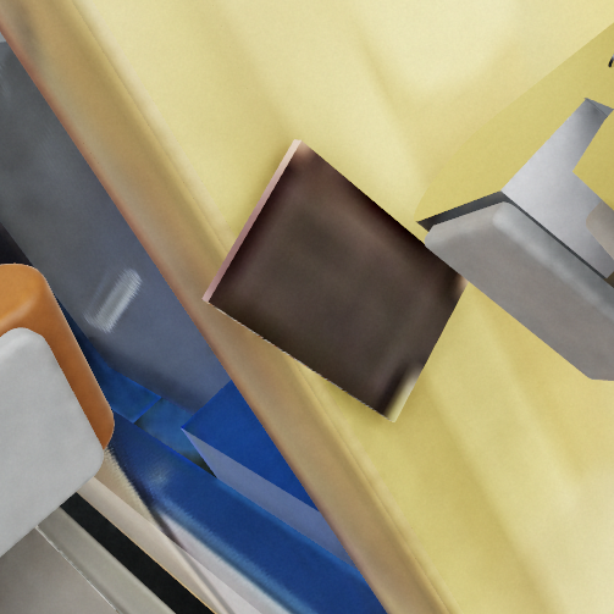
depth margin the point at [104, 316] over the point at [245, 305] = 71.0 centimetres
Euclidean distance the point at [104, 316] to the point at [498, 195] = 76.4 centimetres
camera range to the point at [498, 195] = 9.0 centimetres
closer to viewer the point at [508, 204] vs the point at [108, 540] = the point at [508, 204]
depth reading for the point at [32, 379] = 11.1 centimetres
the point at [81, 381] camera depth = 12.2 centimetres
